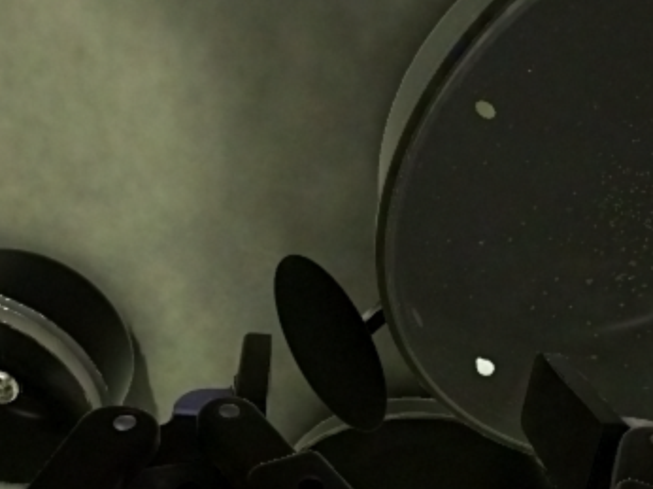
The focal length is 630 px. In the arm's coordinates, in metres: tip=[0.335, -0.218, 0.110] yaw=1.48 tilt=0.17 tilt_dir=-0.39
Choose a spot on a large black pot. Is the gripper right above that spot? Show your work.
Large black pot: at (344, 357)
Going straight down, the gripper lands at: (380, 239)
Error right in the picture ≈ -0.006 m
Error up in the picture ≈ -0.065 m
Picture right, in the arm's axes = (cos(yaw), sin(yaw)) = (cos(1.48), sin(1.48)) = (0.091, 0.996)
Picture up, in the arm's axes = (-sin(yaw), cos(yaw)) = (-0.996, 0.091)
Move = error right * picture right + error up * picture up = -0.006 * (0.091, 0.996) + (-0.065) * (-0.996, 0.091) = (0.064, -0.012) m
Target = tip + move = (0.335, -0.218) + (0.064, -0.012) = (0.399, -0.230) m
Length of the move = sqrt(0.064^2 + (-0.012)^2) = 0.065 m
Lined up (within 0.02 m)? 0.065 >= 0.02, so no
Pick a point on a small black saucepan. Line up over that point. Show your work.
Small black saucepan: at (100, 337)
Going straight down, the gripper lands at: (380, 239)
Error right in the picture ≈ -0.143 m
Error up in the picture ≈ -0.112 m
Picture right, in the arm's axes = (cos(yaw), sin(yaw)) = (cos(1.48), sin(1.48)) = (0.091, 0.996)
Picture up, in the arm's axes = (-sin(yaw), cos(yaw)) = (-0.996, 0.091)
Move = error right * picture right + error up * picture up = -0.143 * (0.091, 0.996) + (-0.112) * (-0.996, 0.091) = (0.099, -0.153) m
Target = tip + move = (0.335, -0.218) + (0.099, -0.153) = (0.434, -0.371) m
Length of the move = sqrt(0.099^2 + (-0.153)^2) = 0.182 m
Lined up before moving (within 0.02 m)? 0.182 >= 0.02, so no
